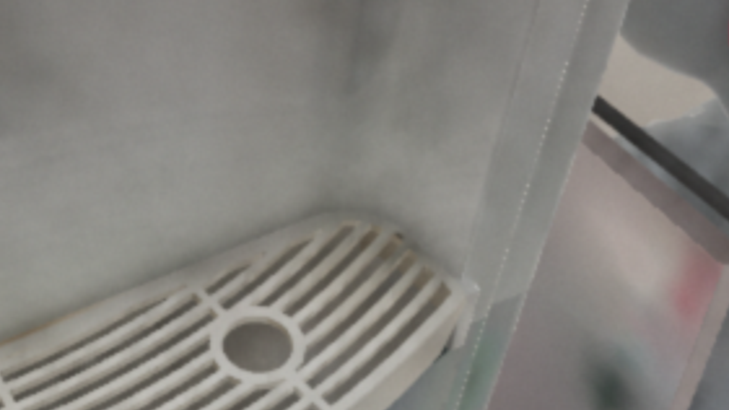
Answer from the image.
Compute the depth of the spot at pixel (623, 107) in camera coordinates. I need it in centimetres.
126.3 cm
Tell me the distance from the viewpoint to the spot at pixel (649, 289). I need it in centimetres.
64.6 cm
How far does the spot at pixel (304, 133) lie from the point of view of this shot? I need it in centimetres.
31.9 cm
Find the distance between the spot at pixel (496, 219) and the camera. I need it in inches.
12.8 in
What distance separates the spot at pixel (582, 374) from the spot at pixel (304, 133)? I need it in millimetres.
435 mm
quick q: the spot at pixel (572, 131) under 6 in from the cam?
No
